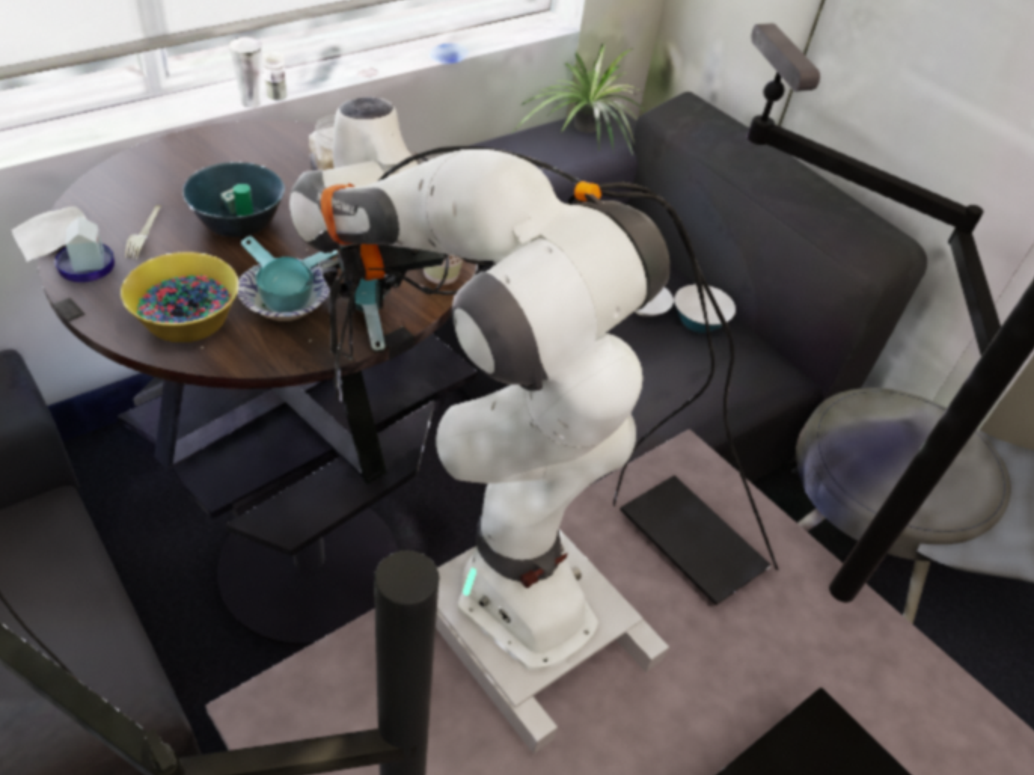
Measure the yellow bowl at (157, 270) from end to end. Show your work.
True span ≈ 16.9 cm
Endpoints: (120, 297), (234, 297)
Span in the image = 234 − 120 = 114 px
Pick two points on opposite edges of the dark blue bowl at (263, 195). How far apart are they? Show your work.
True span ≈ 17.0 cm
Endpoints: (191, 176), (273, 217)
Span in the image = √((273 − 191)² + (217 − 176)²) = 92 px
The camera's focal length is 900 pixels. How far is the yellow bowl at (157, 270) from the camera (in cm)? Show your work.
Depth = focal length × true span ÷ span in the image = 900 × 16.9 ÷ 114 = 133.4 cm
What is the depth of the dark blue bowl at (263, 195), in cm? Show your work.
Depth = focal length × true span ÷ span in the image = 900 × 17.0 ÷ 92 = 166.3 cm
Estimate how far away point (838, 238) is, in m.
2.322
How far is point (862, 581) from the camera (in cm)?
143.2
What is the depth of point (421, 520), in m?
2.542
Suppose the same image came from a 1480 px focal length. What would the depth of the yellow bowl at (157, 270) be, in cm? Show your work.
Depth = focal length × true span ÷ span in the image = 1480 × 16.9 ÷ 114 = 219.4 cm
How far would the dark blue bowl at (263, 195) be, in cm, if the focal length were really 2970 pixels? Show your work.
Depth = focal length × true span ÷ span in the image = 2970 × 17.0 ÷ 92 = 548.8 cm
